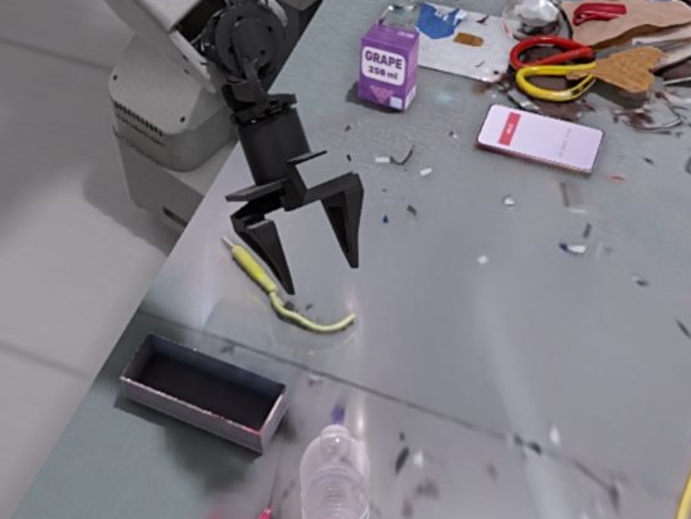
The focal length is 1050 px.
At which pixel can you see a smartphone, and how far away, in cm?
(558,154), 136.0 cm

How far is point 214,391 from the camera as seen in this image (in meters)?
1.148

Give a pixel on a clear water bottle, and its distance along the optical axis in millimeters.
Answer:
(324, 483), 897 millimeters

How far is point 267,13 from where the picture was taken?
89.3cm

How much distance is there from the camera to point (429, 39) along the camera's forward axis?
4.940ft

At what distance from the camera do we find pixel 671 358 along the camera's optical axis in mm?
1187

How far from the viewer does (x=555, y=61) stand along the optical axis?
145.5cm

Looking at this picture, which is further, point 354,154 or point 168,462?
point 354,154

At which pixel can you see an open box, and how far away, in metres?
(196, 399), 1.140 metres

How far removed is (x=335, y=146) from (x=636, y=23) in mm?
450

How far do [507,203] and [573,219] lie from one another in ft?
0.264

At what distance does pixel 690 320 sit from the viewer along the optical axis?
1.219 metres

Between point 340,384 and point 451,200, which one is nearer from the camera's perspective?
point 340,384

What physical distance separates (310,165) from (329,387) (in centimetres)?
38.1

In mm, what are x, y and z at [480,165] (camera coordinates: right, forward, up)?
(170, 1363, 119)

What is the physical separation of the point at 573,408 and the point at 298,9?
2.846ft

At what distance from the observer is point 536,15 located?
1472 mm

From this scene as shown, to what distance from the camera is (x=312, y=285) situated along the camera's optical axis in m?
1.242

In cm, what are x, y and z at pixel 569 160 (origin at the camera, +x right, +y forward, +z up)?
(28.0, 135.3, 12.3)

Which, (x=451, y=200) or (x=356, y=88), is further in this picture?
(x=356, y=88)
